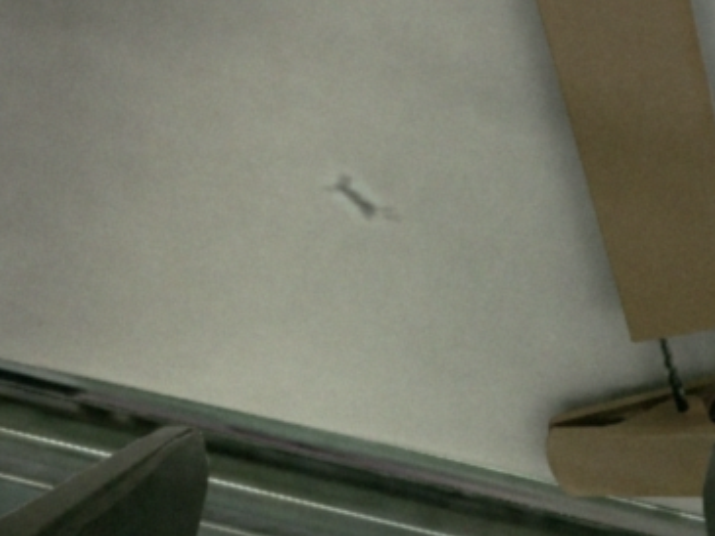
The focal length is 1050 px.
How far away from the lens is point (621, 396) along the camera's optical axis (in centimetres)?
26.2

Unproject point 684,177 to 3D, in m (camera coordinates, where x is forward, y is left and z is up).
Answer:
(0.211, -0.067, 0.019)

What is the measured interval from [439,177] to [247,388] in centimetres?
8.2

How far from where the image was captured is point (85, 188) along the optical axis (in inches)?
10.20

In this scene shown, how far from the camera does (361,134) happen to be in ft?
0.781

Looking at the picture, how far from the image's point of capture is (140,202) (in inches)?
10.17

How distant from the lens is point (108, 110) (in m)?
0.247

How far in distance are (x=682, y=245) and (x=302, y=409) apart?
0.113 meters

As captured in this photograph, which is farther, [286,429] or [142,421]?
[142,421]

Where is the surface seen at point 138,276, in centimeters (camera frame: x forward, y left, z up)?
(27.0, 5.5, -0.2)

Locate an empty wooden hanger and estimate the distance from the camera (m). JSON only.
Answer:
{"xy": [623, 22], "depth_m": 0.197}

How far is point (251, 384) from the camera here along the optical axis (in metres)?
0.281

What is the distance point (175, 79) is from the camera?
240mm

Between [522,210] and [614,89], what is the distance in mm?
45

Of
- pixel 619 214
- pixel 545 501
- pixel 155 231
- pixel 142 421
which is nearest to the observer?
pixel 619 214

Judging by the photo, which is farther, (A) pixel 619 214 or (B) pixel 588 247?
(B) pixel 588 247

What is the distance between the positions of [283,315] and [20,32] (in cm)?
9.1

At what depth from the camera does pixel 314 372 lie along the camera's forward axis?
0.904ft
